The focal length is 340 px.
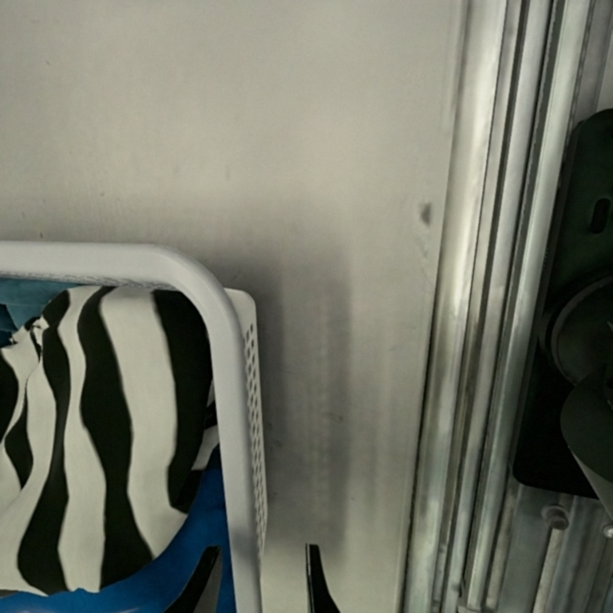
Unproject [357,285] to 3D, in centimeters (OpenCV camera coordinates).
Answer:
(3.2, -1.3, 21.0)

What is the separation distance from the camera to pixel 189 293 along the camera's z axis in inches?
4.72

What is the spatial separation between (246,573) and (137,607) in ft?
0.193

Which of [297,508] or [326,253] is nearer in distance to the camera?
[326,253]

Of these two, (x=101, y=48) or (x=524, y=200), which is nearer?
(x=524, y=200)

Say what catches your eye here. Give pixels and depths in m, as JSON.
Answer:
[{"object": "white plastic basket", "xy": [245, 464], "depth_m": 0.135}]

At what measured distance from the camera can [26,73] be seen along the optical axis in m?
0.237

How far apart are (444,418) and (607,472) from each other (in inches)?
6.42

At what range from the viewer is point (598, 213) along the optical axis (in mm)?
162

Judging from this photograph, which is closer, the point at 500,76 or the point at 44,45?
the point at 500,76

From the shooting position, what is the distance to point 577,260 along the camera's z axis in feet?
0.542

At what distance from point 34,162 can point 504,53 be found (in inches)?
12.61

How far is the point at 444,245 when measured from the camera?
0.670 feet

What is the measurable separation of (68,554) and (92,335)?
10.2 cm

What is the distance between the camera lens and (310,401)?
24.2 centimetres

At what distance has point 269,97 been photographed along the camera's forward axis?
19.6 centimetres

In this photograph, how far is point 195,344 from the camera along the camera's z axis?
0.142 meters

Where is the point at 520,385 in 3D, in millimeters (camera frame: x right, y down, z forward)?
(126, 46, 199)
